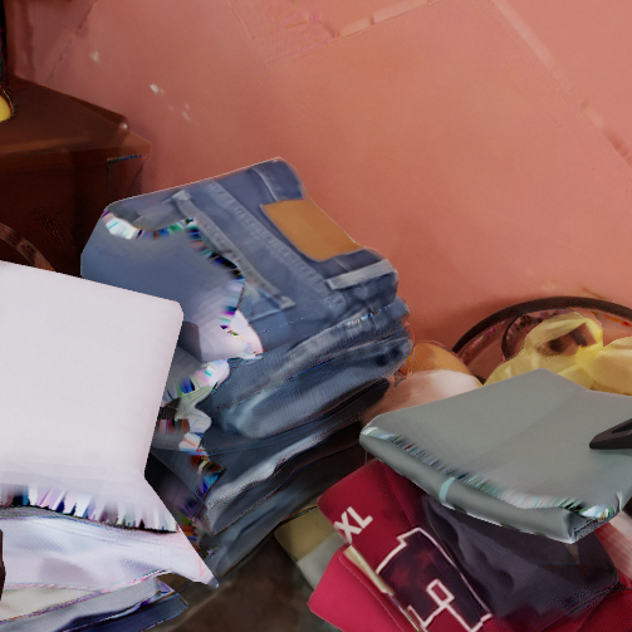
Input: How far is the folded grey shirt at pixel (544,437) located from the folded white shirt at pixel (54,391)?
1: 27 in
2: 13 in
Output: 2
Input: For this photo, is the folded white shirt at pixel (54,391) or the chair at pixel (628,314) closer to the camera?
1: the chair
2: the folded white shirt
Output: 2
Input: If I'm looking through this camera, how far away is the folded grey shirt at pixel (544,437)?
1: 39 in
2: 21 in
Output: 2
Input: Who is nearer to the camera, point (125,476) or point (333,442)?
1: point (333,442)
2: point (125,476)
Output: 2
